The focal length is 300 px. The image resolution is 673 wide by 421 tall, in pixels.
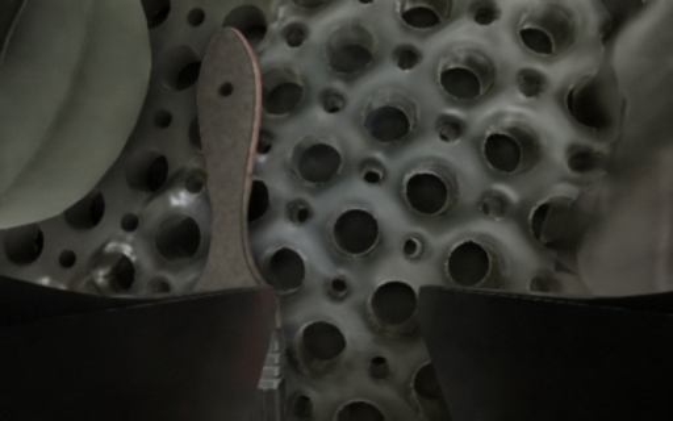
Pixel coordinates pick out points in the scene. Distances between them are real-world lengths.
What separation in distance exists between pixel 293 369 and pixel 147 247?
0.089 meters

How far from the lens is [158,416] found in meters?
0.038

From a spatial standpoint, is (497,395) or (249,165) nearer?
(497,395)

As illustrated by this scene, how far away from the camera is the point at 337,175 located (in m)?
0.135

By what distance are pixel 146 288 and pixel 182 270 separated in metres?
0.020

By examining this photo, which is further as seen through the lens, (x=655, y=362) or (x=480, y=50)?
(x=480, y=50)

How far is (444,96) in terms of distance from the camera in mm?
131

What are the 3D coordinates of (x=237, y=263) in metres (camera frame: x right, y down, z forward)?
(-0.043, 0.023, 0.129)

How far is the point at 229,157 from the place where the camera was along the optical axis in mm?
133

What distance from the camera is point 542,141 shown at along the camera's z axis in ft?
0.410

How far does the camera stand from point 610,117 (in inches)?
4.53

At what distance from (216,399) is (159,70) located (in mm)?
158

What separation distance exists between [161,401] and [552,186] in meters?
0.144

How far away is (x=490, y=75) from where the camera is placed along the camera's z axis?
0.132m

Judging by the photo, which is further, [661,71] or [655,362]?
[661,71]

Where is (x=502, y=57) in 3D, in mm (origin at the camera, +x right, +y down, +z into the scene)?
(71, -66, 129)

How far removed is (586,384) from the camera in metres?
0.035

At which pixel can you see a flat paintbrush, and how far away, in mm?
(230, 178), 132 mm
